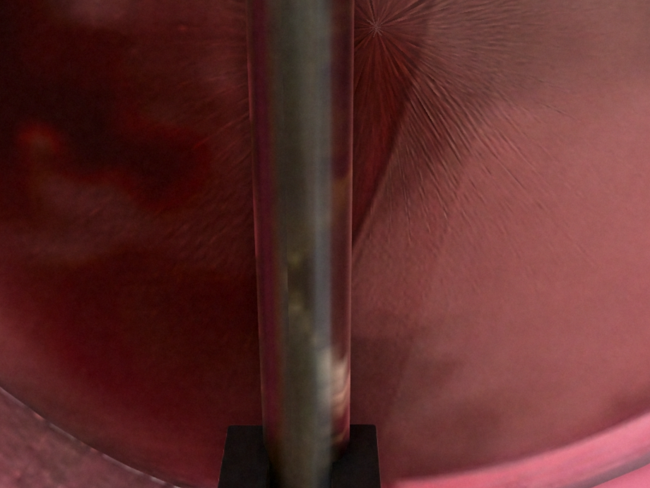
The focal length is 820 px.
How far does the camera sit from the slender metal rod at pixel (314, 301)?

The camera sees the slender metal rod at pixel (314, 301) at a depth of 12.3 cm.

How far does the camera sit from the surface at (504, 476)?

The camera sees the surface at (504, 476) at a depth of 17.8 cm.

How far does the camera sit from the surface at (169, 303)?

The camera sees the surface at (169, 303) at a depth of 16.4 cm.

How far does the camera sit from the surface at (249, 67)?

The camera sees the surface at (249, 67) at a depth of 11.5 cm.

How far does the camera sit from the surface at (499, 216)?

The camera sees the surface at (499, 216) at a depth of 15.3 cm.

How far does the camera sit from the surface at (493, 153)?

The camera sees the surface at (493, 153) at a depth of 14.8 cm.

